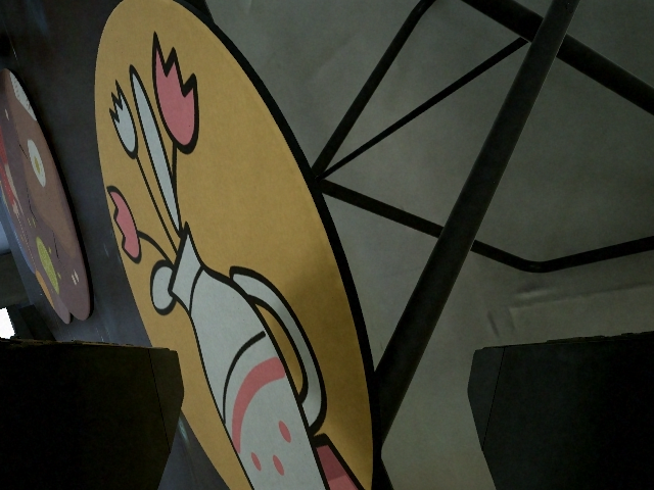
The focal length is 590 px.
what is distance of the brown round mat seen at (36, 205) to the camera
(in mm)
380 mm.

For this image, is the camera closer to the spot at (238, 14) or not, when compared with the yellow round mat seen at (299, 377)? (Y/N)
N.

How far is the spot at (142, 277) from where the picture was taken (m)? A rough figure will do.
0.22 m.

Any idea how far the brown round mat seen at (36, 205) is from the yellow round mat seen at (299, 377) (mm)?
314 mm.

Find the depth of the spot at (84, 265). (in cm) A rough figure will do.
32 cm.

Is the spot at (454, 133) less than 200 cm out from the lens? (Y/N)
Y.

